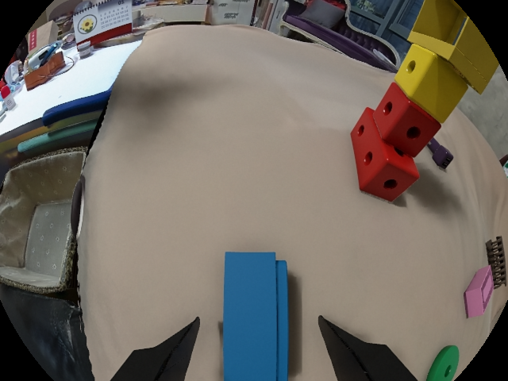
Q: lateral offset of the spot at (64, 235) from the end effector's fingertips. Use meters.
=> Just about 0.294m to the left.
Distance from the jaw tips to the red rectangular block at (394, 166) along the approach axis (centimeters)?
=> 2.7cm along the approach axis.
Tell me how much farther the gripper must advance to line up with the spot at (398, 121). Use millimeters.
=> 19mm from the fingertips.
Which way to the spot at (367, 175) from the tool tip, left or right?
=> Right, I think.
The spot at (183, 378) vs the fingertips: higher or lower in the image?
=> In the image, the spot at (183, 378) appears lower than the fingertips.
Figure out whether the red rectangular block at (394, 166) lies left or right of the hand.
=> Confirmed: right.
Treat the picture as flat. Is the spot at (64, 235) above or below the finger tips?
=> The spot at (64, 235) appears above the finger tips in the picture.
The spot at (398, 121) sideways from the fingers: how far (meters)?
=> Estimate: 0.087m to the right.
